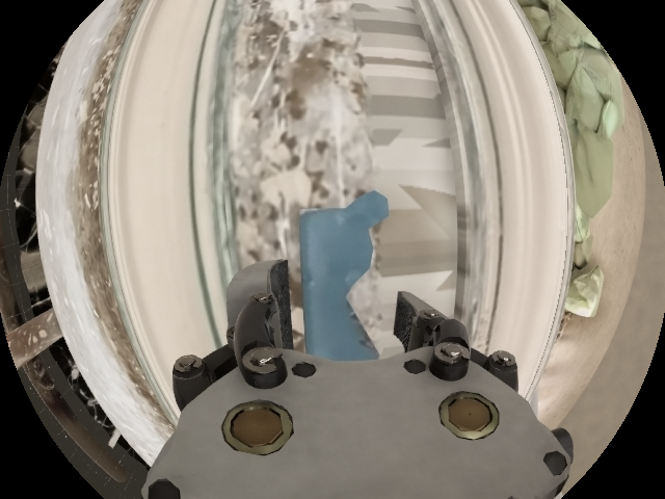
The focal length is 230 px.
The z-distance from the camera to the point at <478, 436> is 25 millimeters.
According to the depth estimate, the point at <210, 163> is 112 millimeters from the camera.
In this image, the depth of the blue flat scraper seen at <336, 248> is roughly 131 millimeters.
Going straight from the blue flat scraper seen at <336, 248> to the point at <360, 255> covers 14 millimeters.
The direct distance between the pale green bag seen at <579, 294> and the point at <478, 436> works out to 1683 millimeters.
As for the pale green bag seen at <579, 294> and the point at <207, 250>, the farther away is the pale green bag seen at <579, 294>.
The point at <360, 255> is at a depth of 132 millimeters.
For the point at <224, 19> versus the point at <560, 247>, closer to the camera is the point at <224, 19>.
